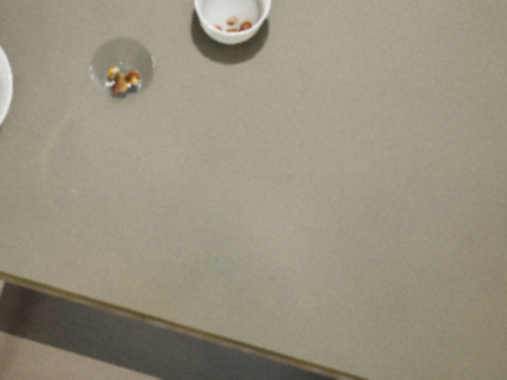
I'm about to grab the clear glass. How wide is it, in cm?
8
In three-dimensional space, how far apart are the clear glass at pixel (x=125, y=49) and the white mug at pixel (x=250, y=3), in cm?
17
